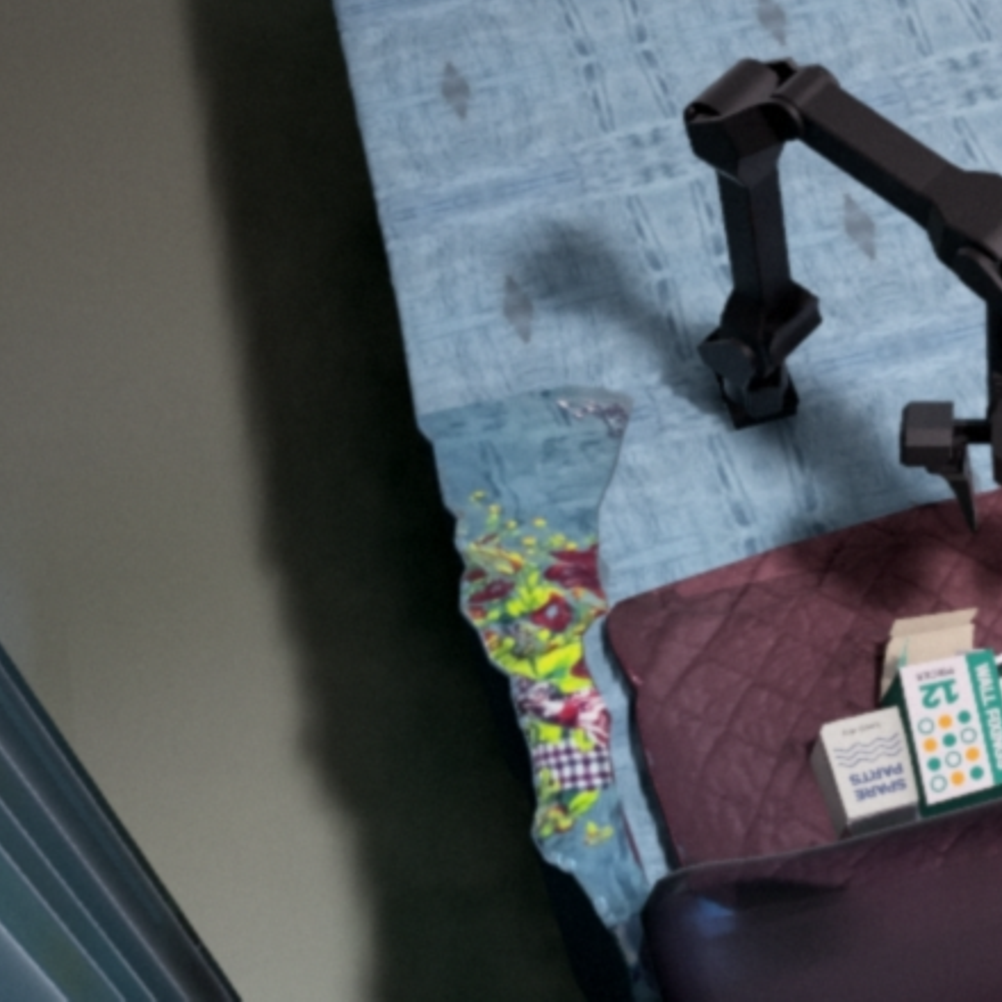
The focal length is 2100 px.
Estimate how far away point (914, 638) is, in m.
1.710
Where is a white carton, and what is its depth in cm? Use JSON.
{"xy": [859, 786], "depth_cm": 161.9}
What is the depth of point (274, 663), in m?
2.351
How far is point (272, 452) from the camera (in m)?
2.524
